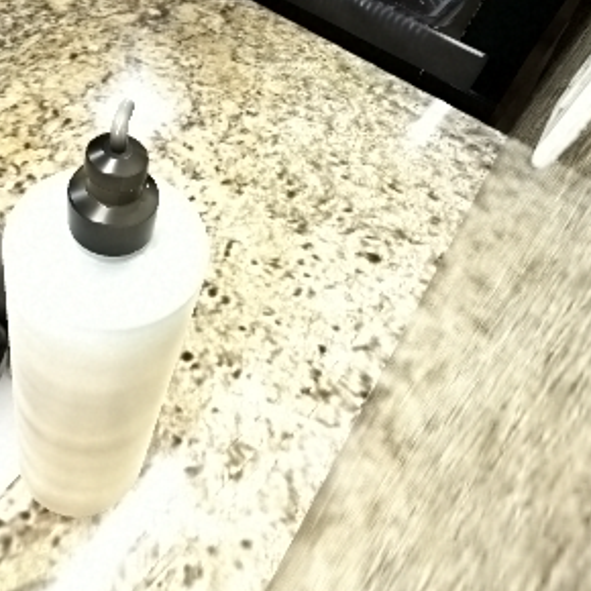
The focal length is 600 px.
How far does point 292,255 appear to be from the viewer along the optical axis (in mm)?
425

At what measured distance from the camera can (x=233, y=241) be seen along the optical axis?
416mm

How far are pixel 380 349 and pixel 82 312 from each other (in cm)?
27.2

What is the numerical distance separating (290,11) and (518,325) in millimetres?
543

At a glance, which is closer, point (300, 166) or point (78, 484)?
point (78, 484)

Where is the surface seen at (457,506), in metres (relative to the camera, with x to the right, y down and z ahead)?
(0.031, 0.041, 0.139)

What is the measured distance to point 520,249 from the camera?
0.231 metres

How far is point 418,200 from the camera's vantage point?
50.0 centimetres

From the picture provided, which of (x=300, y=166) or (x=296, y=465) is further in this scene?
(x=300, y=166)

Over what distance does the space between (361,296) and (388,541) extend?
262mm

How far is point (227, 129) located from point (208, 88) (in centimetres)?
5.5

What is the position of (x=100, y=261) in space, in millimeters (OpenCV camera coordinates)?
(-55, -10, 165)

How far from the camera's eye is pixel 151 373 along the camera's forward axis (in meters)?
0.195

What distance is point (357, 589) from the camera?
0.558ft

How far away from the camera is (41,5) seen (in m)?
0.504

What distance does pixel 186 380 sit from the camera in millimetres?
349
